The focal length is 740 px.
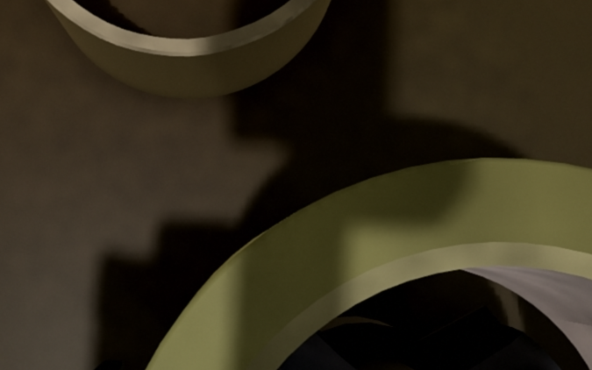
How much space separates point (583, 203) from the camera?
99 mm

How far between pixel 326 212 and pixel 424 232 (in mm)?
13

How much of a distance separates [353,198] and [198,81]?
0.10 metres

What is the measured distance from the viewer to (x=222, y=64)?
0.576ft

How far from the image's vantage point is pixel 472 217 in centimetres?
9.7

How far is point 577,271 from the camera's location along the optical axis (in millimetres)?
98

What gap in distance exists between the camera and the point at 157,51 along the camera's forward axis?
0.16 metres

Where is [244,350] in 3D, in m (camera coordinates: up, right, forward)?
(-0.021, -0.007, 0.093)

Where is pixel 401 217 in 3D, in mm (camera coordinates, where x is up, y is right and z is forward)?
(-4, 13, 96)

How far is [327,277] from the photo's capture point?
0.09 meters

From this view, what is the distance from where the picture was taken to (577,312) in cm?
12.8

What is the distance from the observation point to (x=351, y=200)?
0.314 feet

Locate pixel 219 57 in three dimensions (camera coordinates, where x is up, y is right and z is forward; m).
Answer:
(0.029, -0.018, 0.169)

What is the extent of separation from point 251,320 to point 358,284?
1.4 centimetres

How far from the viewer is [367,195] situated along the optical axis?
0.315 feet

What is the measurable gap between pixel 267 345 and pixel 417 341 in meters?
0.10
